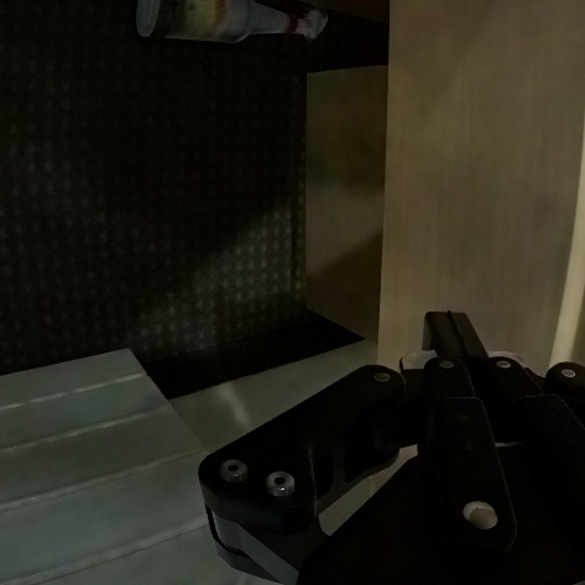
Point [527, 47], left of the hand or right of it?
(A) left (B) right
(B) right
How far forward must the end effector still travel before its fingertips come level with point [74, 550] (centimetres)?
0.6 cm
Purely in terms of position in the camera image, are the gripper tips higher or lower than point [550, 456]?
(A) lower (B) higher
(B) higher
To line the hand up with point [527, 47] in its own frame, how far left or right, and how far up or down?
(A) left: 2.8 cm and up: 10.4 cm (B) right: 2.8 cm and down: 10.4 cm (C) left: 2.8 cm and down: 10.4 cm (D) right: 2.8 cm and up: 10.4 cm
(D) right: 2.8 cm and up: 10.4 cm
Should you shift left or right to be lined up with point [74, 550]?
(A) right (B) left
(B) left
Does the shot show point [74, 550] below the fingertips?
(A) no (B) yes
(B) yes
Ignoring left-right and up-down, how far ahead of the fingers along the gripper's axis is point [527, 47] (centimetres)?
1.3 cm
